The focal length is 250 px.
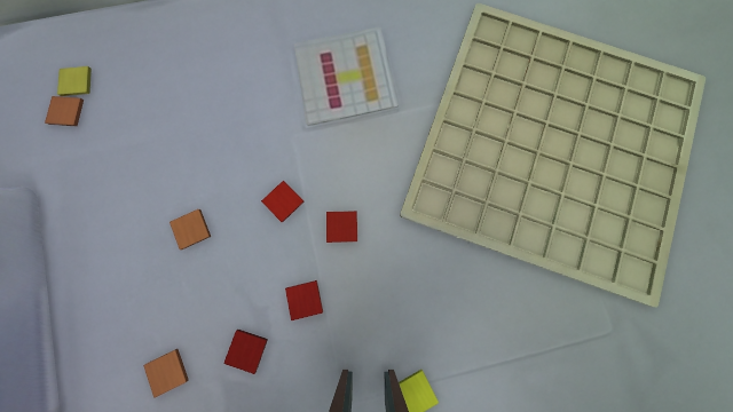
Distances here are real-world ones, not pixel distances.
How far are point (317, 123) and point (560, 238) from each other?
0.23m

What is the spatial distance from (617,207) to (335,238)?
242 mm

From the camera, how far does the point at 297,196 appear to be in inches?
8.31

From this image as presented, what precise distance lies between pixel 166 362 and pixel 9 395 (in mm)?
87

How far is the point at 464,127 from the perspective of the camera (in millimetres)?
219

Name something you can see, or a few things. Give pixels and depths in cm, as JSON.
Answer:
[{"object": "beige grid board", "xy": [498, 167], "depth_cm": 21.4}, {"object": "pattern card", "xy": [362, 79], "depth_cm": 22.8}]

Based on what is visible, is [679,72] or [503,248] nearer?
[503,248]

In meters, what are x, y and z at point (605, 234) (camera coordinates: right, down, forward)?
(0.201, 0.024, 0.209)

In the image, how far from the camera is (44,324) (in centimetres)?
19.3

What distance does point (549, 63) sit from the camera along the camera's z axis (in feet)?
0.75

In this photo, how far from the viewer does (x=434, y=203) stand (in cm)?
21.2

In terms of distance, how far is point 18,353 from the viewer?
174mm

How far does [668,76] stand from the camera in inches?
9.08

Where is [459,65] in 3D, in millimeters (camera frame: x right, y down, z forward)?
(86, -129, 228)

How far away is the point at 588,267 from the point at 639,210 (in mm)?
69

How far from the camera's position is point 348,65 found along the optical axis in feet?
0.75

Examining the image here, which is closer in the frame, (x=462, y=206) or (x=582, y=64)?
(x=462, y=206)
